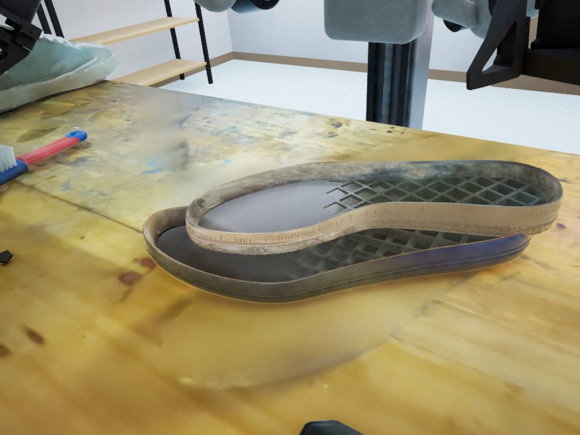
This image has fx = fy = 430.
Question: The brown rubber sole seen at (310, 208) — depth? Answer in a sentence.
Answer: That's 31.2cm.

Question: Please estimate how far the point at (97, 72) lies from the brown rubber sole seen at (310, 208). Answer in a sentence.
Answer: They're about 62.4cm apart.

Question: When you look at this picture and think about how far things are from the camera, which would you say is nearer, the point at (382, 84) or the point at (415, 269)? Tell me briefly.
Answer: Should be the point at (415, 269).

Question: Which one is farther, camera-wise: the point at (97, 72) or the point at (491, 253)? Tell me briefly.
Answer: The point at (97, 72), I'd say.

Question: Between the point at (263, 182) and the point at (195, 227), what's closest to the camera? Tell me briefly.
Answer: Looks like the point at (195, 227).

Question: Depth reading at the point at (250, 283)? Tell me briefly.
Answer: 26.5cm, roughly.

